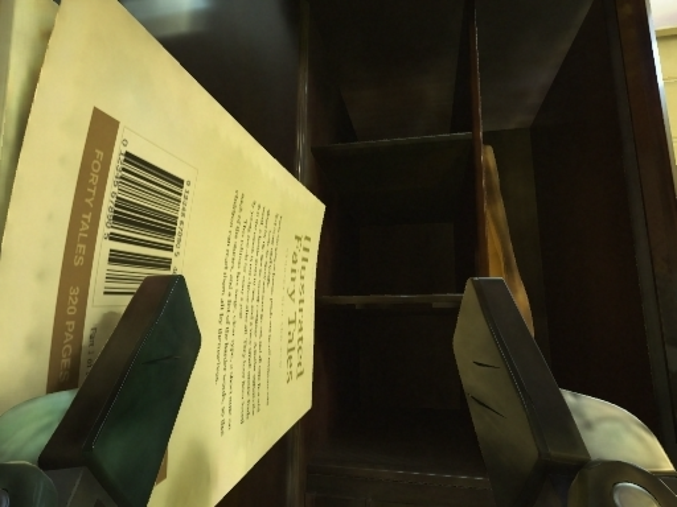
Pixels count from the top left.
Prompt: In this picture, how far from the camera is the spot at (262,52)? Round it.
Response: 10 in

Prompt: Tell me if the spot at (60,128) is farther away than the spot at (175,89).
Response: no

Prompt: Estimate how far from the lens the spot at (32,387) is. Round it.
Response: 3 in

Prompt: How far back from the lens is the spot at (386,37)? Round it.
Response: 15 in

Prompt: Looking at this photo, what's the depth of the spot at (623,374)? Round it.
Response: 12 in

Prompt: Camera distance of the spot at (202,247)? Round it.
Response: 5 in

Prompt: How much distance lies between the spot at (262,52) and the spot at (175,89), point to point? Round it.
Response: 7 in

